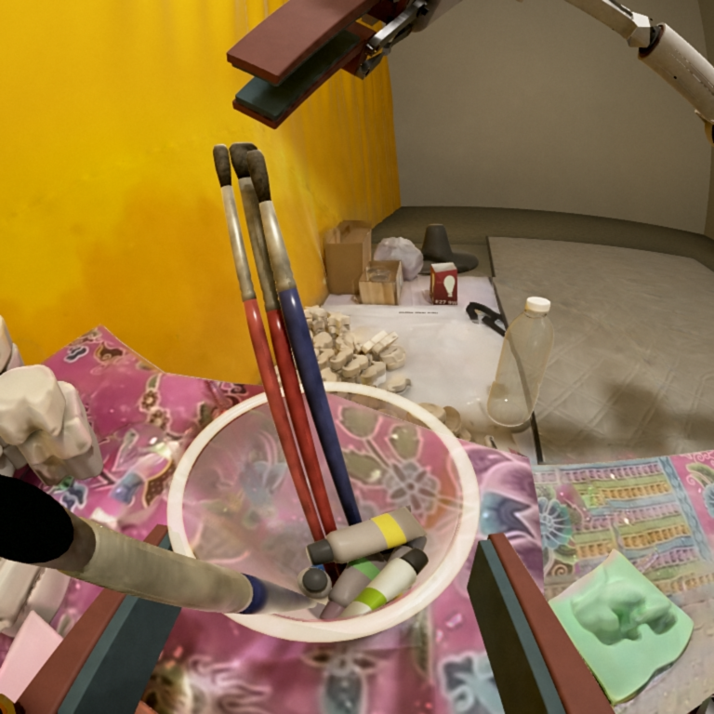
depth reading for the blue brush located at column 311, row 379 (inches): 3.9
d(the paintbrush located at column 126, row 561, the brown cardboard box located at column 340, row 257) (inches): 48.3
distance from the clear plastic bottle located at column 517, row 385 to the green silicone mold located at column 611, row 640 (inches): 18.2
